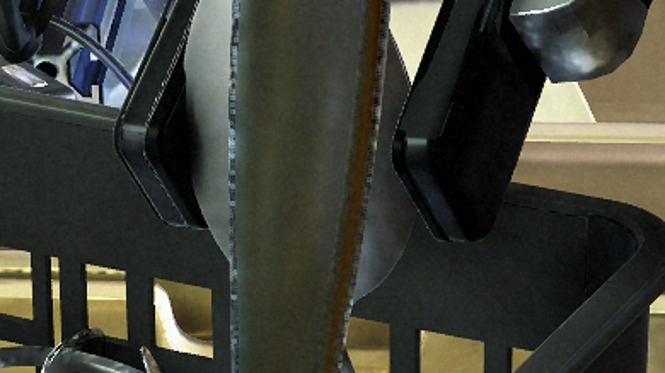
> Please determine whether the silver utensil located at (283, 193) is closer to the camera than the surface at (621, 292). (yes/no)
Yes
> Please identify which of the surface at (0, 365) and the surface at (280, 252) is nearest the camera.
The surface at (280, 252)
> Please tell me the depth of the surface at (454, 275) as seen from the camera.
56.6 cm
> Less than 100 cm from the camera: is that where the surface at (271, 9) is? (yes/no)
Yes
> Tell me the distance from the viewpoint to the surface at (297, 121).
44.1 cm
